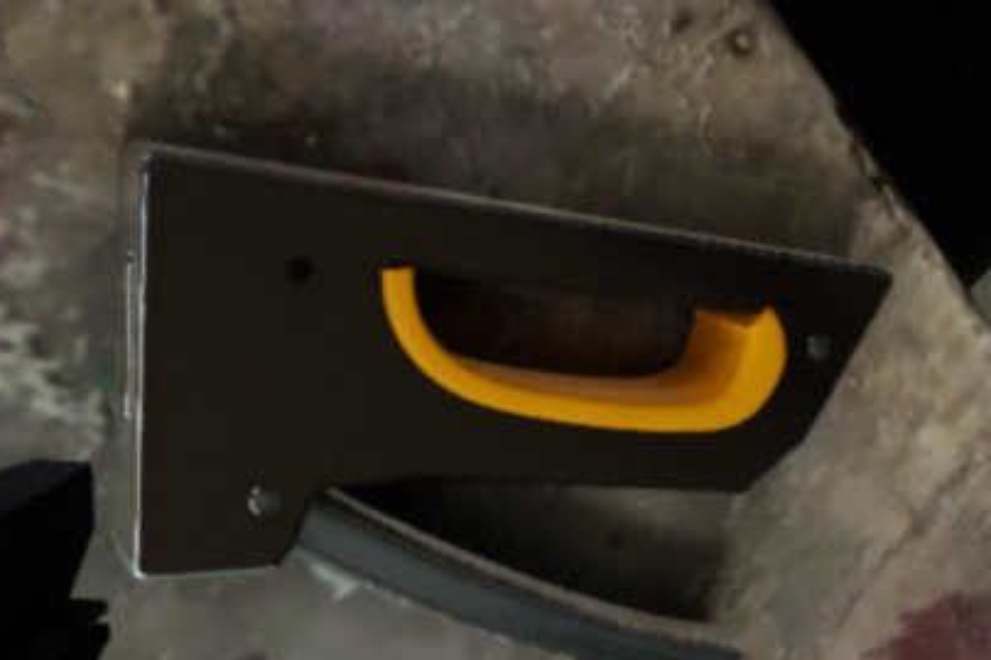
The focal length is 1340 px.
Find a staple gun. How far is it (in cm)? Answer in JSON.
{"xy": [271, 280], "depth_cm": 24.3}
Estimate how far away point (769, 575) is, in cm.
35.3
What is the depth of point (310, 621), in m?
0.29
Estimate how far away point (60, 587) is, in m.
0.17
